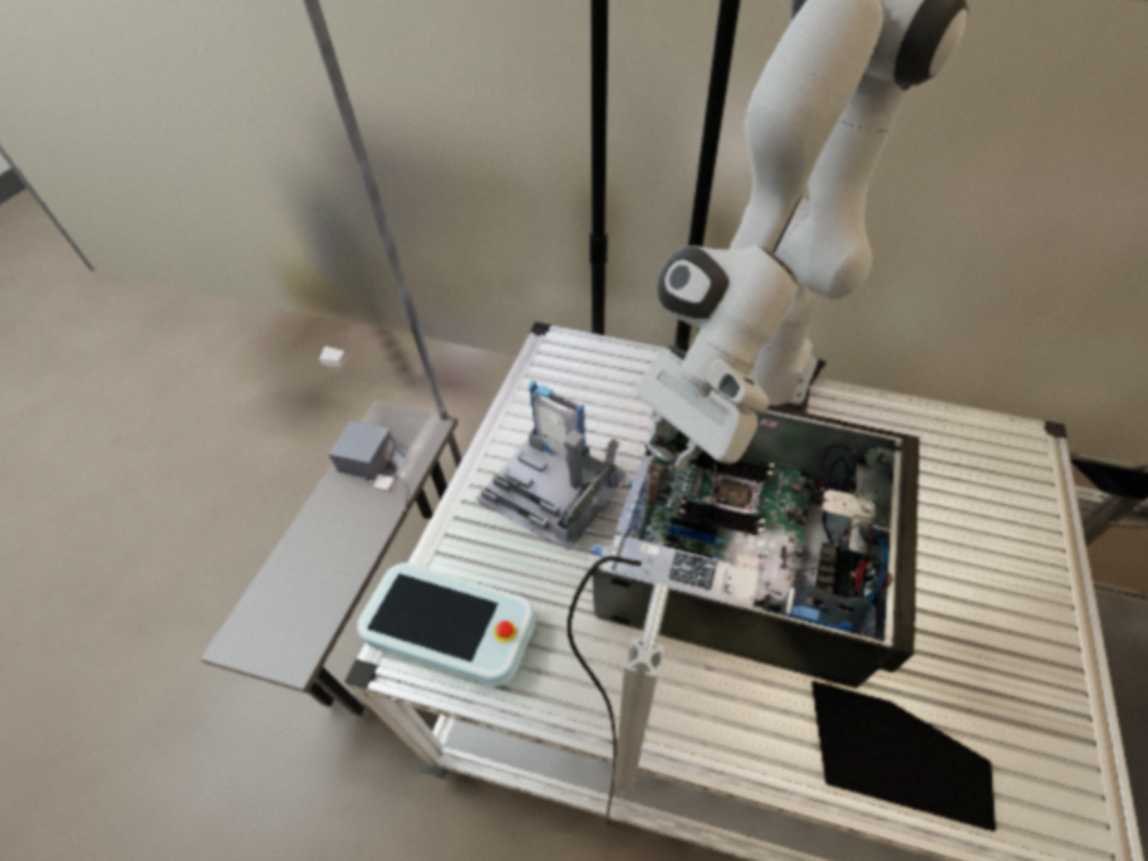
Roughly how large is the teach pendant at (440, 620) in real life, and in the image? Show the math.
Actual size ≈ 27.0 cm
Edges: (371, 599), (525, 647)
Size in pixels = √((525 − 371)² + (647 − 599)²) = 161 px
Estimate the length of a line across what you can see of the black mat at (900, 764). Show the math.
Actual size ≈ 14.3 cm
Edges: (890, 802), (915, 714)
Size in pixels = √((915 − 890)² + (802 − 714)²) = 91 px
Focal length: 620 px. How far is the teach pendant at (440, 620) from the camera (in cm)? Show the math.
Depth = focal length × actual size / size in pixels = 620 × 27.0 / 161 = 104.0 cm
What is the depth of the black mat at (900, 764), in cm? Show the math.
Depth = focal length × actual size / size in pixels = 620 × 14.3 / 91 = 97.4 cm
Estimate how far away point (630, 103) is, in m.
1.563
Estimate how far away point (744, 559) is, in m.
1.090
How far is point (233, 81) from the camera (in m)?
1.796
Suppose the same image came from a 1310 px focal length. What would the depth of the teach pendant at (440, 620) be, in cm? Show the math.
Depth = focal length × actual size / size in pixels = 1310 × 27.0 / 161 = 219.7 cm
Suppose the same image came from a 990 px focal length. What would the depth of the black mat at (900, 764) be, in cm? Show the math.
Depth = focal length × actual size / size in pixels = 990 × 14.3 / 91 = 155.6 cm
